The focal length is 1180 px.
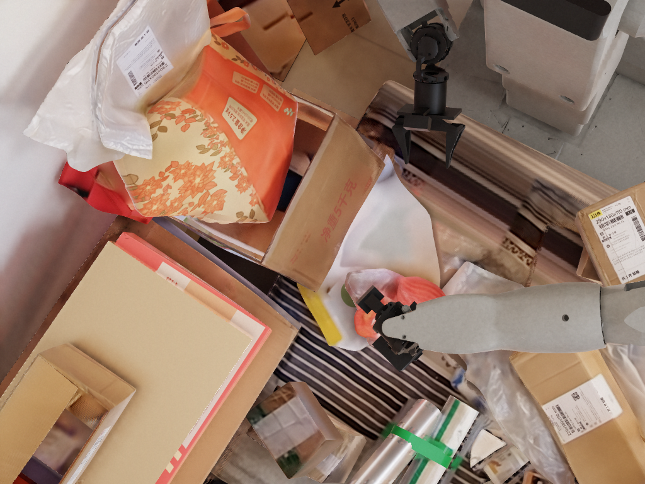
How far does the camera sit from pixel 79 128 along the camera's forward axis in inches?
67.17

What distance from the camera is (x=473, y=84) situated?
2.504 meters

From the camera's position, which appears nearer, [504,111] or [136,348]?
[136,348]

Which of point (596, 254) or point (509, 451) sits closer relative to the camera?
point (596, 254)

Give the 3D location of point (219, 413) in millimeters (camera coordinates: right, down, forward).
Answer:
(-178, 296, 2041)

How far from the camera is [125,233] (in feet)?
6.344

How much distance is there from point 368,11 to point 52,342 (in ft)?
4.061

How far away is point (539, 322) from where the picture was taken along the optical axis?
1.737 meters

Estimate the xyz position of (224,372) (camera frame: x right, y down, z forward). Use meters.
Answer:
(-0.156, 0.208, 1.878)

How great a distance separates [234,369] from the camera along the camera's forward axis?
6.358 ft

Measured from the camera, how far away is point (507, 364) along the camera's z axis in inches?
84.27

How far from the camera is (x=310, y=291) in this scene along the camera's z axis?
2.282 metres

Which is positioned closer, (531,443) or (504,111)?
(531,443)

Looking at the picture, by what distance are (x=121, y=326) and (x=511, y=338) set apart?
0.612m

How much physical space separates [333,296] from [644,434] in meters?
0.625

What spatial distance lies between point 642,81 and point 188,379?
1.171 m

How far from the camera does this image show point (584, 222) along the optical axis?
1.954 m
